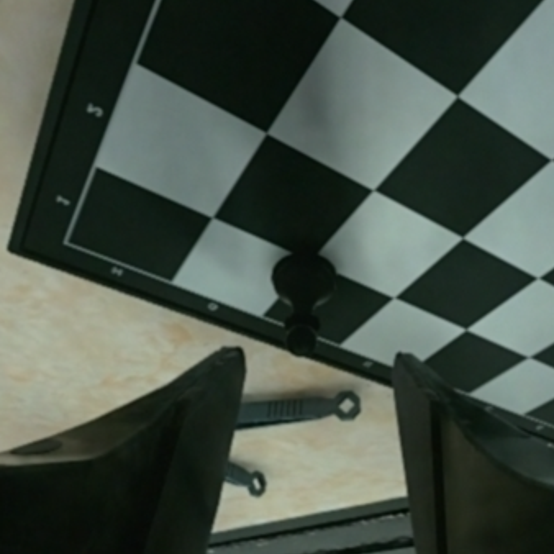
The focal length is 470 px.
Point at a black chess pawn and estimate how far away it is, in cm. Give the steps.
Position in the image: (315, 276)
Opposite edges: (304, 252), (304, 356)
Span in pixels = 356 - 252 = 104 px
Actual span ≈ 3.3 cm
Distance = focal length * actual span / span in pixels = 470 * 3.3 / 104 = 14.9 cm
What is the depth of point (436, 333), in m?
0.184
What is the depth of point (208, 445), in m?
0.109
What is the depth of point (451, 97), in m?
0.118
